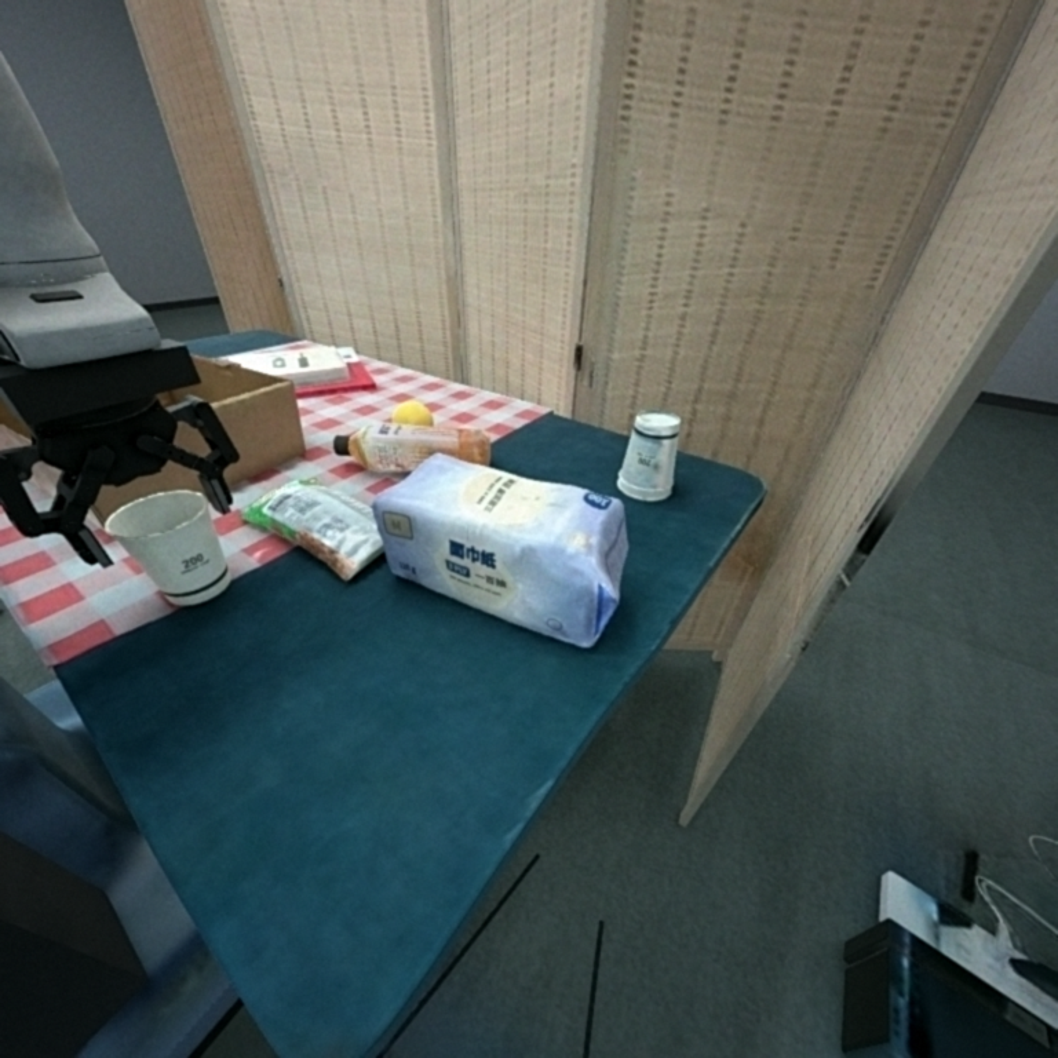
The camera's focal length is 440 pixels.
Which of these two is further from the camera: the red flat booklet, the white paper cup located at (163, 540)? The red flat booklet
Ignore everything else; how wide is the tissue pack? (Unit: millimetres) Approximately 129mm
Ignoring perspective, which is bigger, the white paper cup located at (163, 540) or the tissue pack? The tissue pack
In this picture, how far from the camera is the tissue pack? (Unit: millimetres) Approximately 365mm
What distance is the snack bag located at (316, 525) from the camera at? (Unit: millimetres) Approximately 463mm
